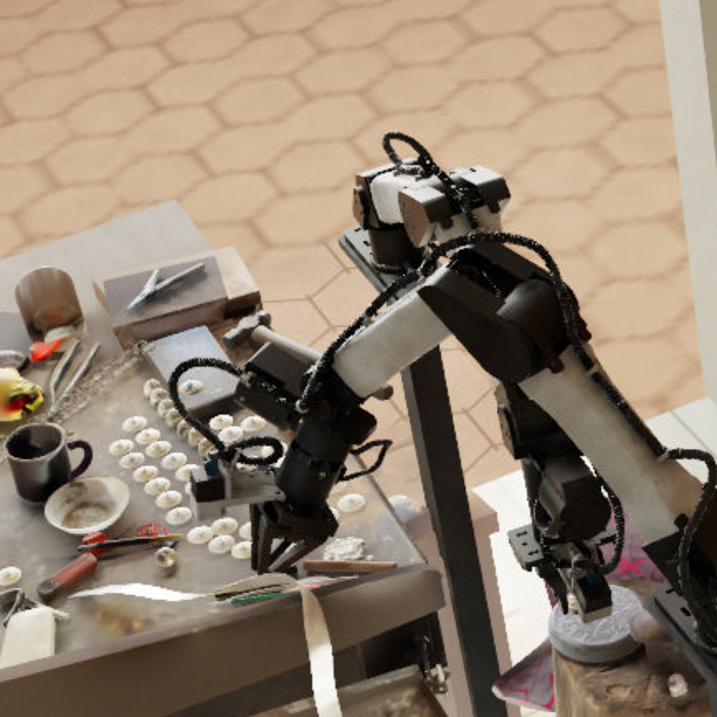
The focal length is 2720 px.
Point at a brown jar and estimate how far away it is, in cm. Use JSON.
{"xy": [53, 311], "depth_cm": 319.5}
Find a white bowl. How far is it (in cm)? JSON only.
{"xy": [108, 503], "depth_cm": 294.6}
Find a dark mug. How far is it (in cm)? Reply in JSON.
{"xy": [40, 466], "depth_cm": 294.5}
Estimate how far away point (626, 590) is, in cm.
292.6
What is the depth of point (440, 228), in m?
2.793
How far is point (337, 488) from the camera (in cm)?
290.2
